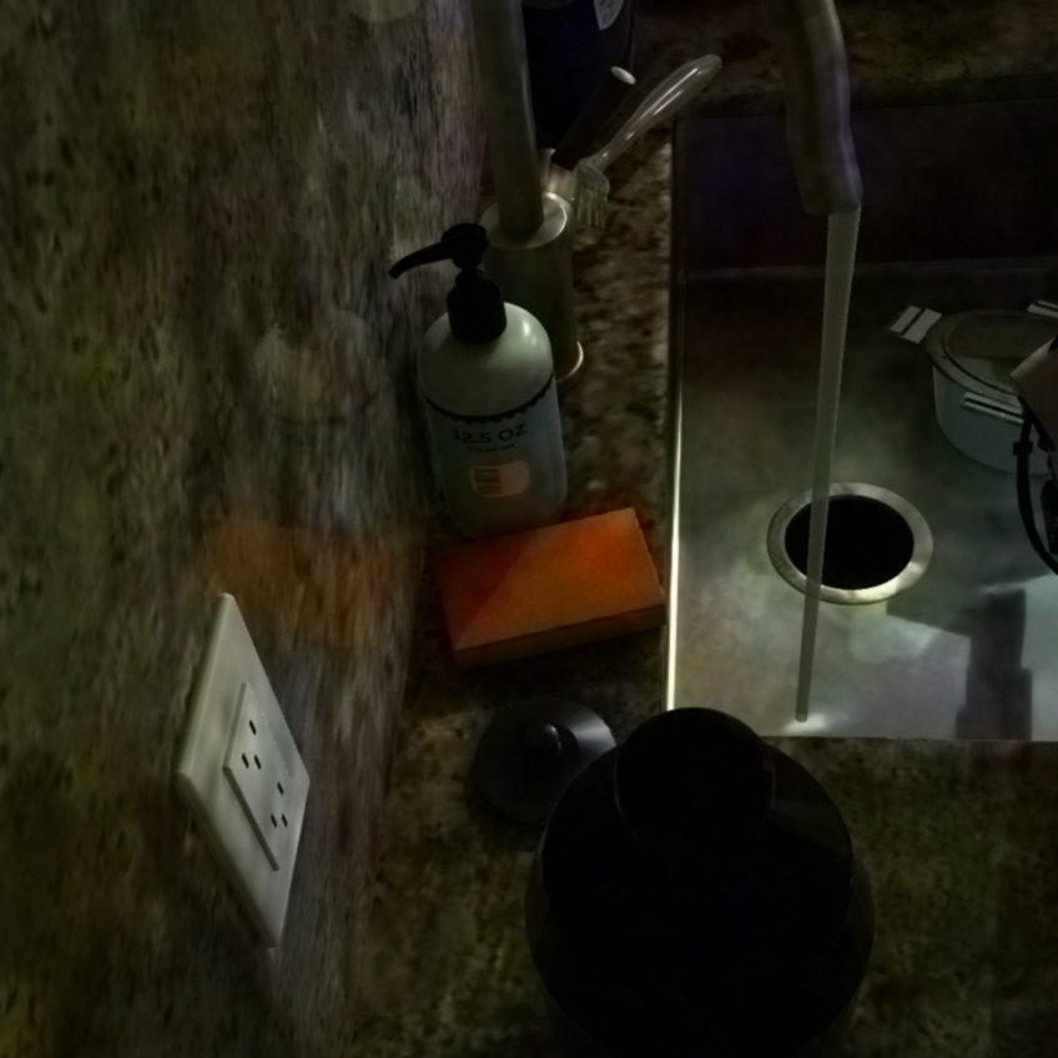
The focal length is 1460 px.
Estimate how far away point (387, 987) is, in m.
0.642
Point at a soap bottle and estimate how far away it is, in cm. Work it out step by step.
Pixel: (505, 418)
Opposite edges: (430, 433), (558, 409)
Apparent span = √((558 − 430)² + (433 − 409)²) = 130 px
Actual span ≈ 6.6 cm
Depth = focal length × actual span / apparent span = 1460 × 6.6 / 130 = 74.1 cm
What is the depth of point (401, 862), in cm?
67.8
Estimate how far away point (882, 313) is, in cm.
106.9
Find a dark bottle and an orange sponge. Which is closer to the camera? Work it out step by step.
Dark bottle: pixel (734, 952), depth ≈ 37.5 cm
Orange sponge: pixel (606, 569), depth ≈ 74.0 cm
Depths: 37.5 < 74.0
Answer: dark bottle
